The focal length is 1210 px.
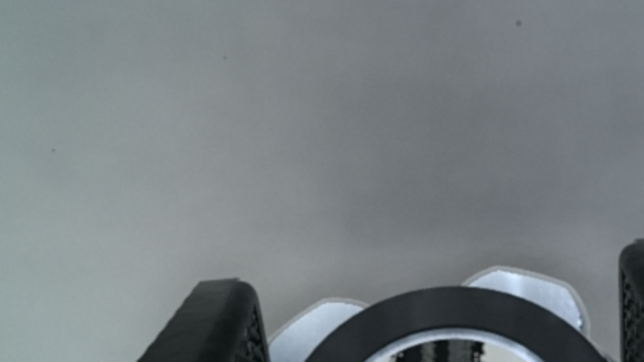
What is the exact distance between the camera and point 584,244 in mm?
156

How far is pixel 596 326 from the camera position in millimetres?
161

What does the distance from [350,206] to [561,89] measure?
0.03 metres

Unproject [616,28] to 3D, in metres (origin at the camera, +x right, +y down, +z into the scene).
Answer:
(0.036, -0.019, 0.144)

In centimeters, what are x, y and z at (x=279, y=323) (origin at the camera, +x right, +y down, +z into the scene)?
(-0.6, 1.9, 16.3)

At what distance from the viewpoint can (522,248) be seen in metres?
0.16

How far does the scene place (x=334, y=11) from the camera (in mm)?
145

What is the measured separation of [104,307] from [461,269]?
4.8 cm

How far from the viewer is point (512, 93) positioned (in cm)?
14.8

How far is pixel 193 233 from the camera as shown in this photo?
0.518 feet

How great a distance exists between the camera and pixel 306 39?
146 millimetres

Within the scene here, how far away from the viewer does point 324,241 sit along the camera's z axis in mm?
158

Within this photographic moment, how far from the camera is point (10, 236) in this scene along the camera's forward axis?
0.16 metres

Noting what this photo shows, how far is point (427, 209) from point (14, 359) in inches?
2.35

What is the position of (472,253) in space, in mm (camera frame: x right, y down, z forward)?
(20, 10, 158)
